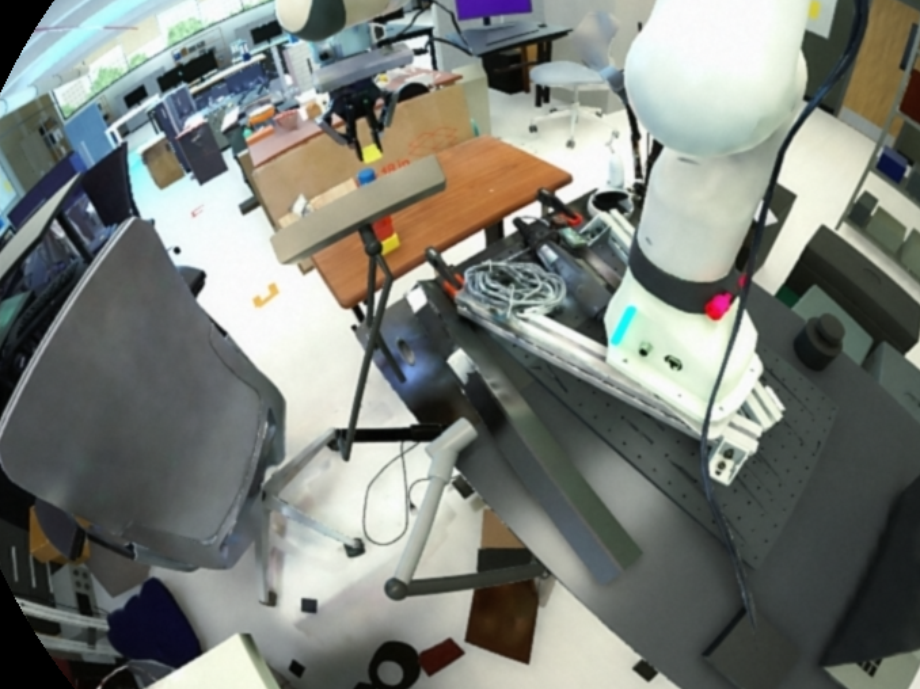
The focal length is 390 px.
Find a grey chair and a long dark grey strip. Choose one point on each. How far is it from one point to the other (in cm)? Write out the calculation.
Grey chair: at (162, 408), depth ≈ 44.0 cm
Long dark grey strip: at (565, 488), depth ≈ 42.1 cm
Offset across the image ≈ 63.0 cm
Depth offset = 44.0 − 42.1 = 1.9 cm
Total distance = √(offset across the image² + depth offset²) = √(63.0² + 1.9²) = 63.0 cm
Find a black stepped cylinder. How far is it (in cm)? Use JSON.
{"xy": [816, 334], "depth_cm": 50.4}
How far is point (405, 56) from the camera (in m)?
0.404
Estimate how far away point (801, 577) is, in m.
0.337
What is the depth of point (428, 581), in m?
0.310
